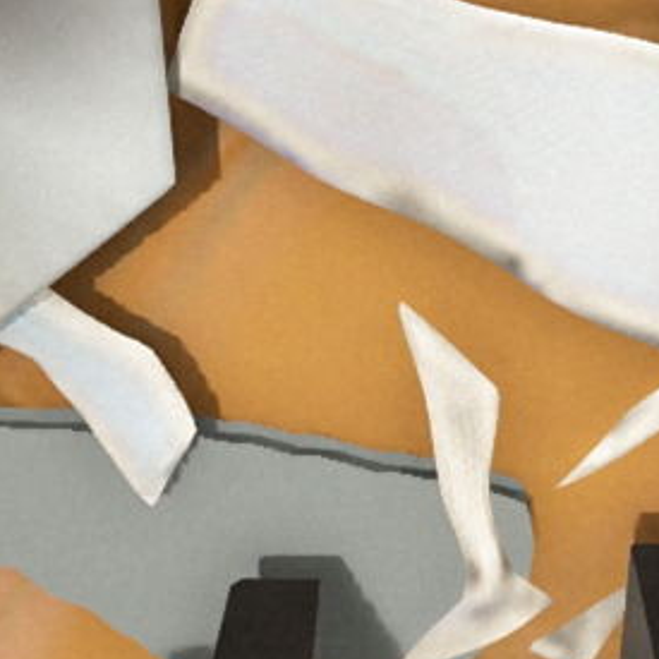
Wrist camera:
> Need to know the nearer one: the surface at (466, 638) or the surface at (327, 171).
The surface at (327, 171).
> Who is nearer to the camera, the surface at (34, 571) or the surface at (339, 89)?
The surface at (339, 89).
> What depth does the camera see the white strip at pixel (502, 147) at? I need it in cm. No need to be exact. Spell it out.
Eleven centimetres.
